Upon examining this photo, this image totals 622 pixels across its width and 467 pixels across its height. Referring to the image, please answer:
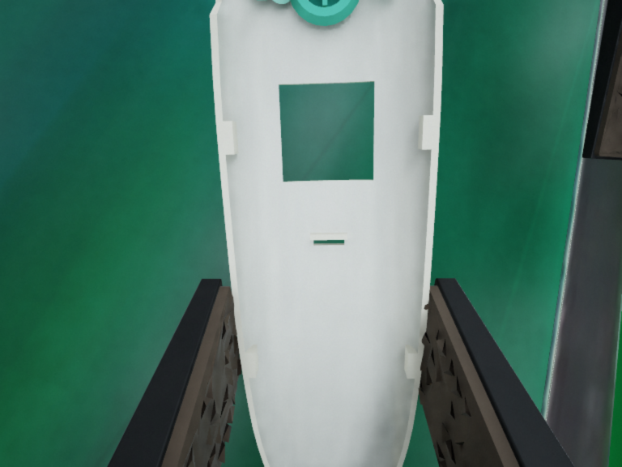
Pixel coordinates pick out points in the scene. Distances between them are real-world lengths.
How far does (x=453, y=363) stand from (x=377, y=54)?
58mm

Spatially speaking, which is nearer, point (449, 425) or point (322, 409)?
point (449, 425)

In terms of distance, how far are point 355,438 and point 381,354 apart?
0.075 feet

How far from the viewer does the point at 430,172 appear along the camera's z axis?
0.07 metres

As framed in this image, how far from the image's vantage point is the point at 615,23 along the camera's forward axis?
0.440ft

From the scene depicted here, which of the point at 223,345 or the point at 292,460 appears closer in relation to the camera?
the point at 223,345

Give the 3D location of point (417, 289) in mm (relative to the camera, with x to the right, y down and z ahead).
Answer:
(22, 11, 82)

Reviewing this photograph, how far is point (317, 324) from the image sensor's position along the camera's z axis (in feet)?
0.30

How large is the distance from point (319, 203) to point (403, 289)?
2.6 cm

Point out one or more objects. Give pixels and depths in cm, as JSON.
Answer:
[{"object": "white thermometer shell", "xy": [367, 297], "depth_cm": 8.9}]

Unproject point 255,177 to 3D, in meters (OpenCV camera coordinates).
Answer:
(-0.011, -0.012, 0.082)

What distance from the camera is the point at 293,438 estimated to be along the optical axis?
0.315 feet

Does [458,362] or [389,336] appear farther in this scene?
[389,336]

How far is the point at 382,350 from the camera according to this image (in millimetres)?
91

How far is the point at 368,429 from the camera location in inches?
3.74

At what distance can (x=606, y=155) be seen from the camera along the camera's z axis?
14.1cm

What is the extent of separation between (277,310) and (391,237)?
30 millimetres

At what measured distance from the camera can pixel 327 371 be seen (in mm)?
94
